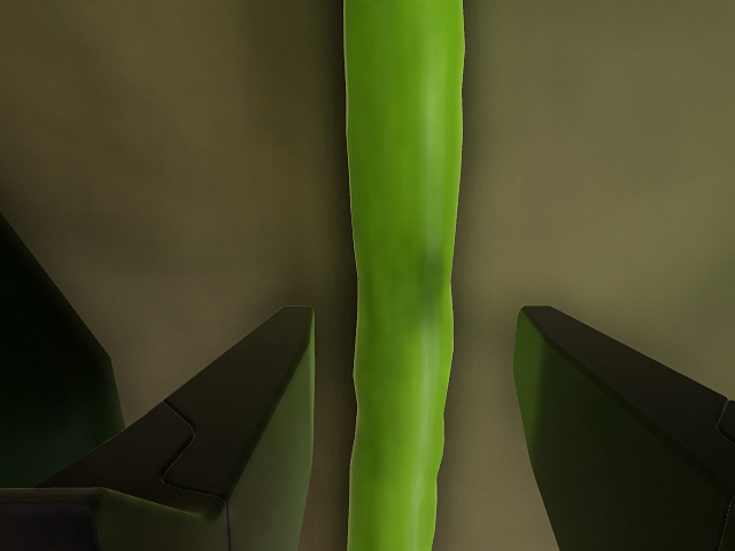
depth reading for the long green vegetable near (395,153) (inches): 4.3
spatial distance the spot at pixel (639,418) to the long green vegetable near (395,153) (inches): 1.9
farther item, the spot at pixel (79,357) vs the spot at pixel (639,418): spot at pixel (79,357)
depth of the spot at pixel (69,451) (inches): 4.1
the spot at pixel (262,462) vs the spot at pixel (373,160) closest: spot at pixel (262,462)
measured depth of the spot at pixel (38,278) (inches): 4.1
distance between the spot at pixel (262,462) and the spot at pixel (69,451) (inches): 1.8
range to the spot at pixel (418,29) (inches): 4.1
